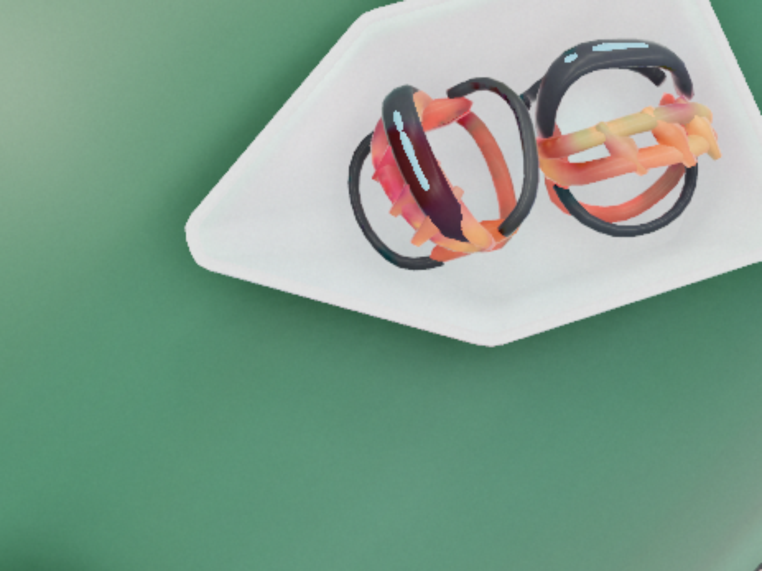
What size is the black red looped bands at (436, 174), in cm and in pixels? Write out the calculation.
True size ≈ 4.6 cm
Endpoints: (347, 183), (539, 164)
Size in the image = √((539 - 347)² + (183 - 164)²) = 193 px
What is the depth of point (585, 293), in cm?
31.0
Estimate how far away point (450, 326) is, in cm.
29.7
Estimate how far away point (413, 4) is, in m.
0.318
